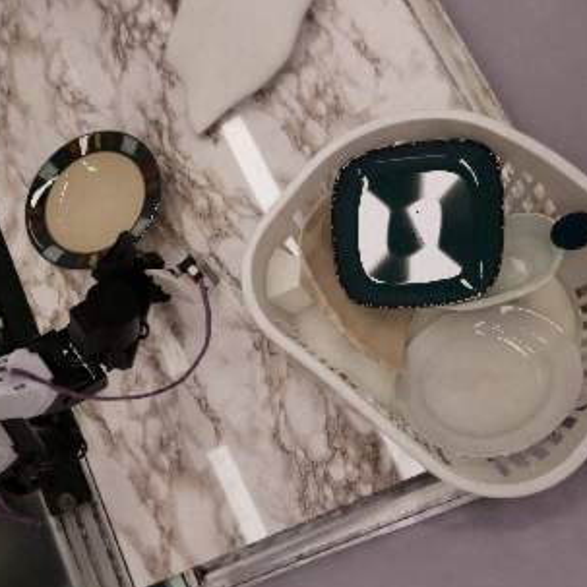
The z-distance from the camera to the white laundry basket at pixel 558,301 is 67.8 cm.
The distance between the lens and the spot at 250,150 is 79.5 cm.
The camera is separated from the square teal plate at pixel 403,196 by 63.4 cm.
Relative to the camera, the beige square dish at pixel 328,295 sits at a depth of 60.2 cm.
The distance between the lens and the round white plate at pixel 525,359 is 62.7 cm.
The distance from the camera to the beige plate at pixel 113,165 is 78.4 cm.
